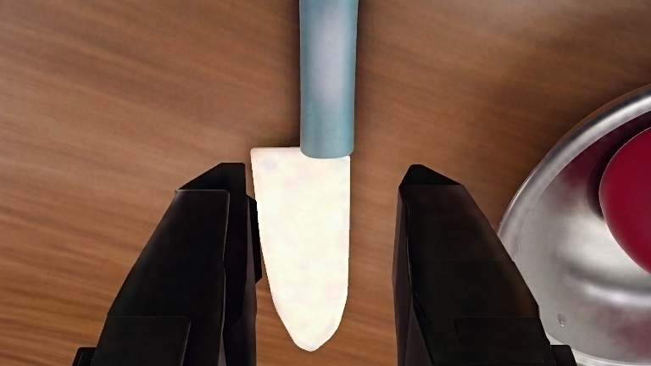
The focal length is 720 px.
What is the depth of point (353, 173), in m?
0.198
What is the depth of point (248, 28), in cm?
17.2
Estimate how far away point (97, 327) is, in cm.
23.2
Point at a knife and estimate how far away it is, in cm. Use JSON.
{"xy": [298, 243], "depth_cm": 20.6}
